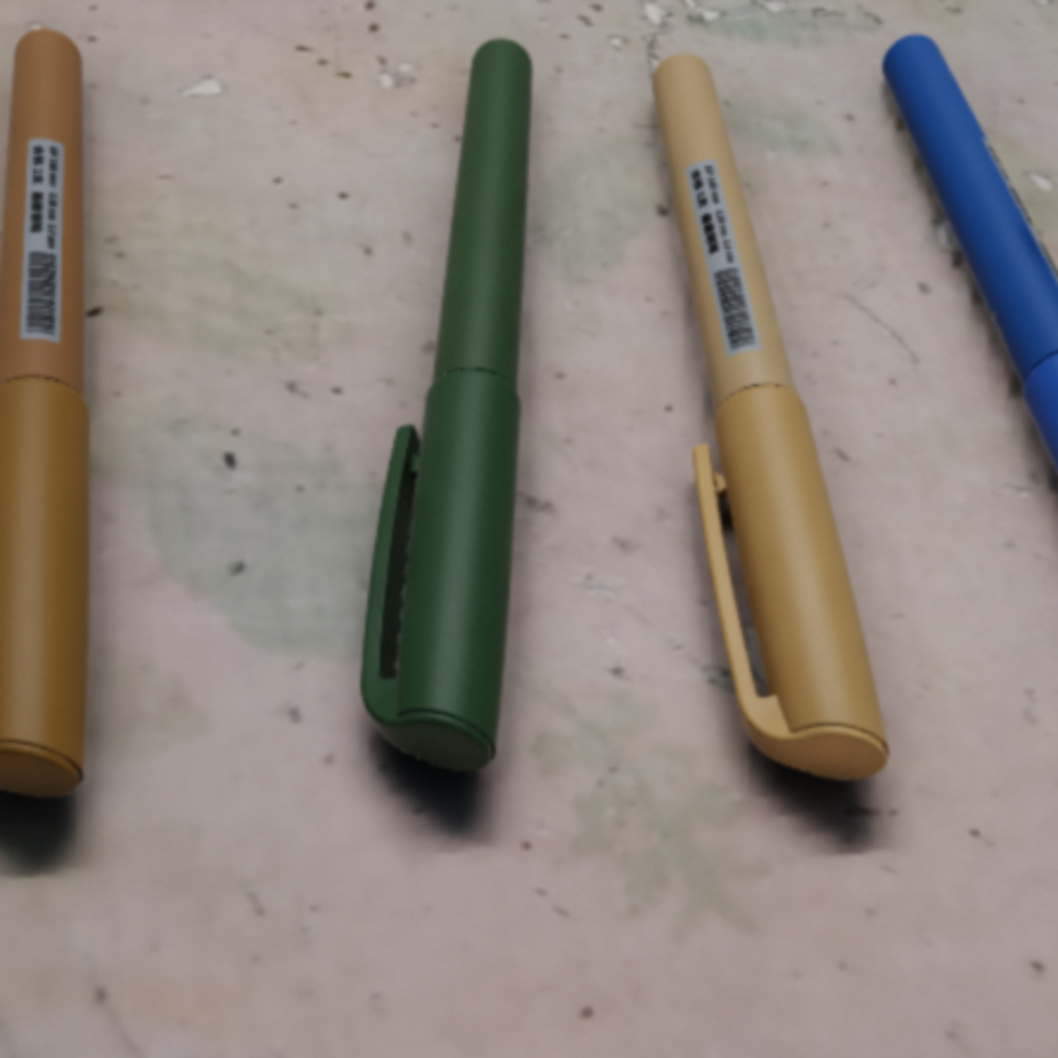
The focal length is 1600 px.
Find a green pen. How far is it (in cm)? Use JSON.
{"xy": [463, 316], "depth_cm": 22.2}
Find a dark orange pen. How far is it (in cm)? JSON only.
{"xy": [32, 190], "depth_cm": 22.8}
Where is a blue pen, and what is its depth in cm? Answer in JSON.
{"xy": [1033, 292], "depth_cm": 23.8}
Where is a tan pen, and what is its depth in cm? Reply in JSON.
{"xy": [712, 228], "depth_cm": 24.0}
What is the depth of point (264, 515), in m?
0.213
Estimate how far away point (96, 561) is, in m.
0.206
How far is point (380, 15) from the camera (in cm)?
27.9
